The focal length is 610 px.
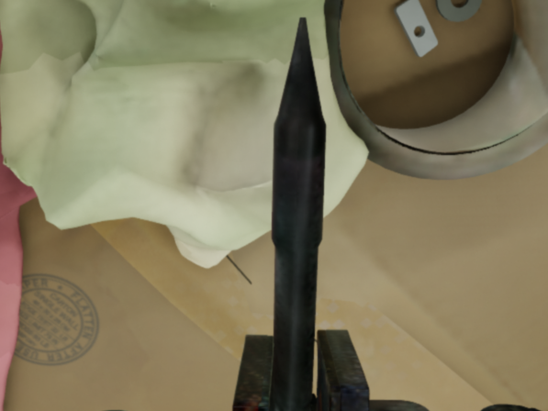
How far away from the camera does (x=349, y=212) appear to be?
0.278 meters

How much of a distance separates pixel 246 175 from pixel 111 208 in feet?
0.161

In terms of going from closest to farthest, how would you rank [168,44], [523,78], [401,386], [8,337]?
[168,44]
[523,78]
[8,337]
[401,386]

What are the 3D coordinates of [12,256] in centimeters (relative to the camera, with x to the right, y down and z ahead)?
(-11.4, 2.2, 26.1)

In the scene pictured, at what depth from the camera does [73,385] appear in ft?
0.951

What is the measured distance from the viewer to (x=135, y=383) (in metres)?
0.293

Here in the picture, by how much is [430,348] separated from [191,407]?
12.2 centimetres

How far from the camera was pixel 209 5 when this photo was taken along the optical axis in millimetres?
148

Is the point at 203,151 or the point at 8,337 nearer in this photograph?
the point at 203,151

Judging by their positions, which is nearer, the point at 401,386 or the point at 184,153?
the point at 184,153

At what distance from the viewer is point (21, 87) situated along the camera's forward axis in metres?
0.216

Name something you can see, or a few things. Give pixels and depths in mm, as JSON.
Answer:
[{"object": "washer", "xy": [454, 16], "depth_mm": 254}, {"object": "rectangular block", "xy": [408, 19], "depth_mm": 252}]

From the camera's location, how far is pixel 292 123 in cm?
12.1

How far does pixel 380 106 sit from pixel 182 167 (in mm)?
98

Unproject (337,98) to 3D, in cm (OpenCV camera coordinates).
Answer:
(2.2, -3.7, 21.1)

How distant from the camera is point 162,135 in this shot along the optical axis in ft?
0.695

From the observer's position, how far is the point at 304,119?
121 millimetres
